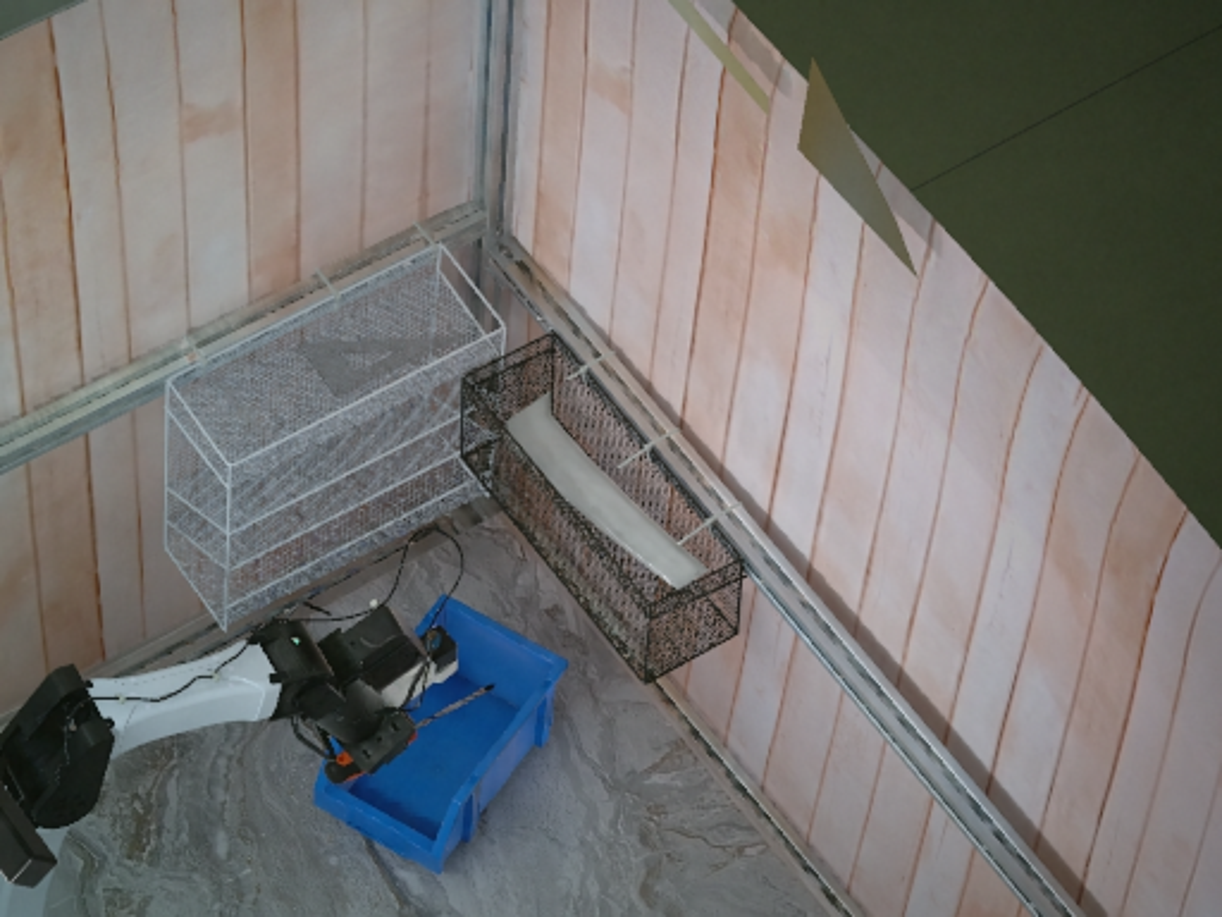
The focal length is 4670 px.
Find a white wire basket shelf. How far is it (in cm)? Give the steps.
Location: (235, 493)
Edges: (164, 521), (505, 345)
Apparent span = sqrt((505 - 164)^2 + (521 - 345)^2) = 384 px
True span: about 39.8 cm
Distance from the camera = focal length * true span / apparent span = 4670 * 39.8 / 384 = 484.0 cm
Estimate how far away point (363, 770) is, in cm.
447.7
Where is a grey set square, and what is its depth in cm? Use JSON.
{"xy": [316, 354], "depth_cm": 456.6}
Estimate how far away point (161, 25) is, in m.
4.17
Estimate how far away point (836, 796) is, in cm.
464.7
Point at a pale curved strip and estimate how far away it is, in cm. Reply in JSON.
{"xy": [650, 543], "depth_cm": 448.1}
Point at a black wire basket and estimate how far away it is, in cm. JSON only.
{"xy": [655, 612], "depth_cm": 444.5}
